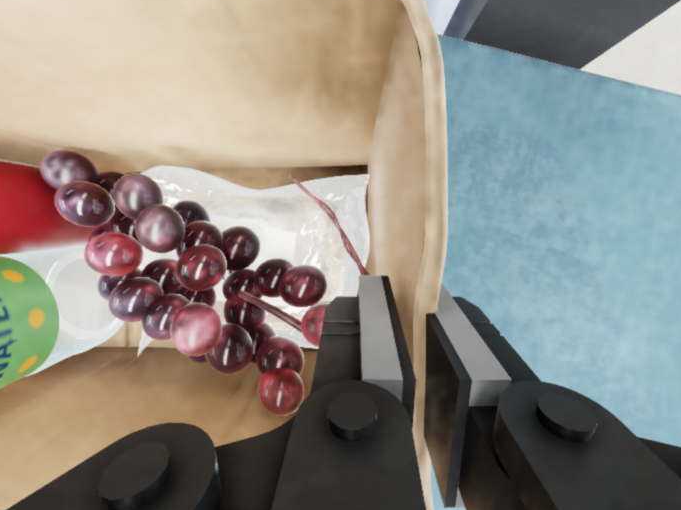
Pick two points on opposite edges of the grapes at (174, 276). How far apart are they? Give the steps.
True span ~ 5.5 cm
Endpoints: (143, 327), (210, 219)
Apparent span = sqrt((210 - 143)**2 + (327 - 219)**2) = 127 px
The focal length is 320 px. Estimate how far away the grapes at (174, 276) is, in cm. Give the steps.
Depth = focal length * true span / apparent span = 320 * 5.5 / 127 = 13.9 cm
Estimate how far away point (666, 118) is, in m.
0.254
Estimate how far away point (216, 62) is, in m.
0.079
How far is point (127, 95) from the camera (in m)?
0.098
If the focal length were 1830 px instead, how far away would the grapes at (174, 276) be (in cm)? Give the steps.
Depth = focal length * true span / apparent span = 1830 * 5.5 / 127 = 79.3 cm
